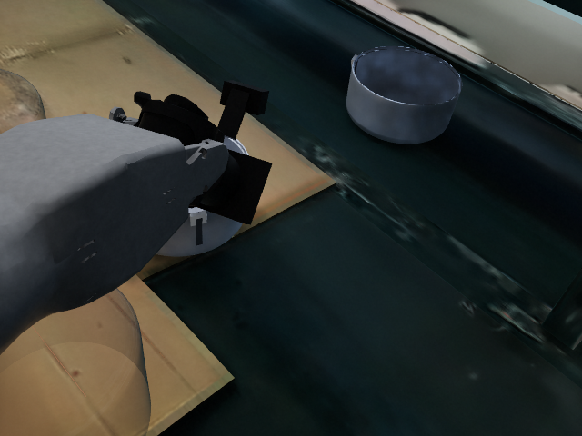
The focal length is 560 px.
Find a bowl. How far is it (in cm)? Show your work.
Location: (410, 113)
Opposite edges: (348, 88), (456, 102)
Span in pixels = √((456 - 348)² + (102 - 88)²) = 109 px
Physical span ≈ 16.2 cm
Depth = focal length · physical span / span in pixels = 560 · 16.2 / 109 = 83.2 cm
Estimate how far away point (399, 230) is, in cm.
72.5
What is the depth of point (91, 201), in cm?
31.5
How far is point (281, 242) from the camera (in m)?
0.69
